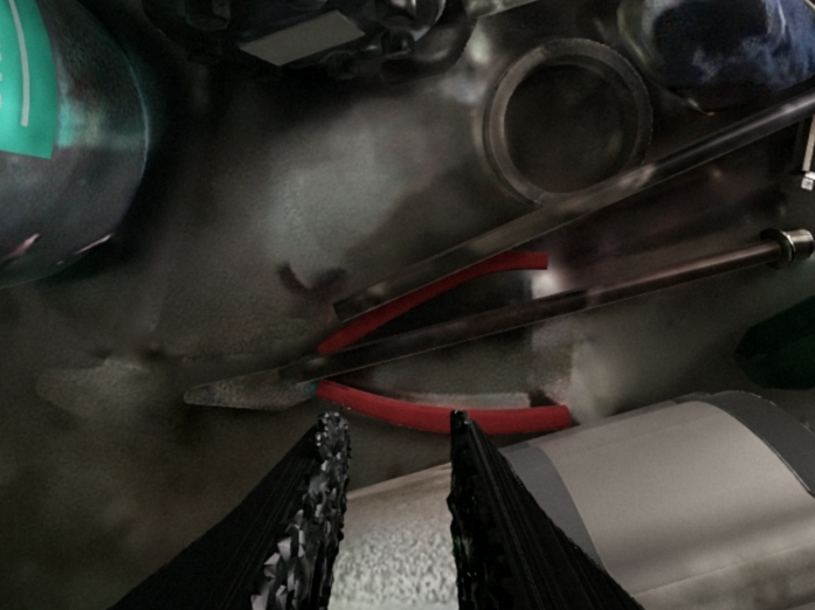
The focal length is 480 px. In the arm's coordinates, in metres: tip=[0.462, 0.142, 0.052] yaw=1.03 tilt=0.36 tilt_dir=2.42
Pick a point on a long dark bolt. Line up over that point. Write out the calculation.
Long dark bolt: at (497, 320)
Spot straight below the gripper: (391, 336)
Gap right in the picture ≈ 0.039 m
Gap up in the picture ≈ 0.007 m
Picture right, in the arm's axes = (cos(yaw), sin(yaw)) = (cos(1.03), sin(1.03)) = (0.515, 0.857)
Picture up, in the arm's axes = (-sin(yaw), cos(yaw)) = (-0.857, 0.515)
Move = gap right × picture right + gap up × picture up = 0.039 × (0.515, 0.857) + 0.007 × (-0.857, 0.515) = (0.014, 0.037) m
New position = tip + move = (0.462, 0.142) + (0.014, 0.037) = (0.476, 0.179) m
Length of the move = √(0.014² + 0.037²) = 0.040 m
Lined up before moving (within 0.02 m)? 0.040 ≥ 0.02, so no
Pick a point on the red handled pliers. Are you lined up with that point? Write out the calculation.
Red handled pliers: at (275, 394)
Spot straight below the gripper: (391, 336)
Gap right in the picture ≈ -0.044 m
Gap up in the picture ≈ -0.023 m
Picture right, in the arm's axes = (cos(yaw), sin(yaw)) = (cos(1.03), sin(1.03)) = (0.515, 0.857)
Picture up, in the arm's axes = (-sin(yaw), cos(yaw)) = (-0.857, 0.515)
Move = gap right × picture right + gap up × picture up = -0.044 × (0.515, 0.857) + (-0.023) × (-0.857, 0.515) = (-0.003, -0.050) m
New position = tip + move = (0.462, 0.142) + (-0.003, -0.050) = (0.459, 0.092) m
Length of the move = √((-0.003)² + (-0.050)²) = 0.050 m
Lined up (within 0.02 m)? 0.050 ≥ 0.02, so no
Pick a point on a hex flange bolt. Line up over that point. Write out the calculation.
Hex flange bolt: at (805, 146)
Spot straight below the gripper: (391, 336)
Gap right in the picture ≈ 0.156 m
Gap up in the picture ≈ 0.073 m
Picture right, in the arm's axes = (cos(yaw), sin(yaw)) = (cos(1.03), sin(1.03)) = (0.515, 0.857)
Picture up, in the arm's axes = (-sin(yaw), cos(yaw)) = (-0.857, 0.515)
Move = gap right × picture right + gap up × picture up = 0.156 × (0.515, 0.857) + 0.073 × (-0.857, 0.515) = (0.018, 0.171) m
New position = tip + move = (0.462, 0.142) + (0.018, 0.171) = (0.480, 0.313) m
Length of the move = √(0.018² + 0.171²) = 0.172 m
Lined up before moving (within 0.02 m)? 0.172 ≥ 0.02, so no
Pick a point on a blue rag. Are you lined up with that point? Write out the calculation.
Blue rag: at (698, 13)
Spot straight below the gripper: (391, 336)
Gap right in the picture ≈ 0.105 m
Gap up in the picture ≈ 0.115 m
Picture right, in the arm's axes = (cos(yaw), sin(yaw)) = (cos(1.03), sin(1.03)) = (0.515, 0.857)
Picture up, in the arm's axes = (-sin(yaw), cos(yaw)) = (-0.857, 0.515)
Move = gap right × picture right + gap up × picture up = 0.105 × (0.515, 0.857) + 0.115 × (-0.857, 0.515) = (-0.044, 0.149) m
New position = tip + move = (0.462, 0.142) + (-0.044, 0.149) = (0.418, 0.291) m
Length of the move = √((-0.044)² + 0.149²) = 0.155 m
Lined up (within 0.02 m)? 0.155 ≥ 0.02, so no
